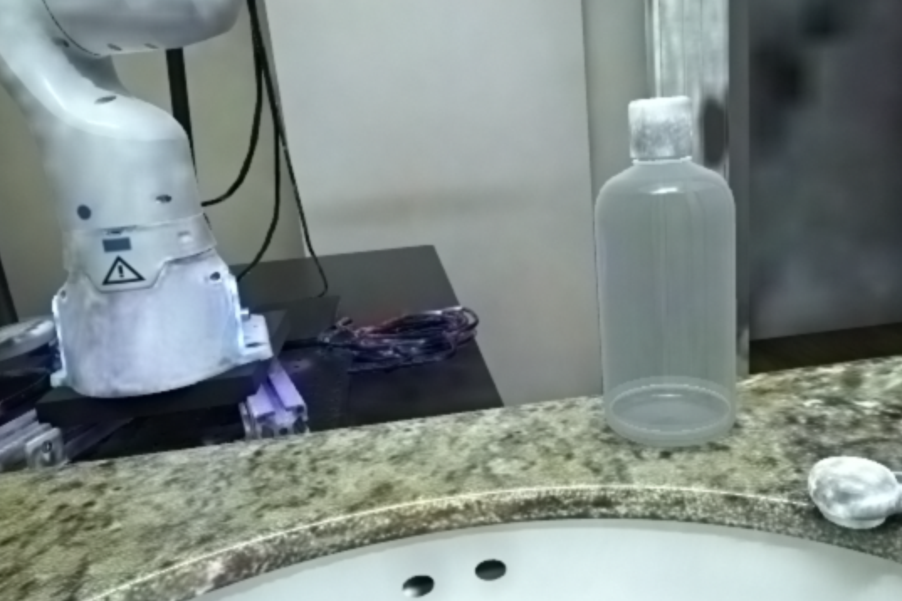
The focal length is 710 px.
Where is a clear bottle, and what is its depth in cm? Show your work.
Location: (664, 304)
Edges: (664, 156), (666, 446)
Size in the image = √((666 - 664)² + (446 - 156)²) = 290 px
Real size ≈ 13.5 cm
Distance from the camera = focal length · real size / size in the image = 710 · 13.5 / 290 = 33.1 cm
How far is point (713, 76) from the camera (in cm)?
132.8
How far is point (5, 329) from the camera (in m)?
0.73
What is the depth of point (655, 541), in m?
0.31
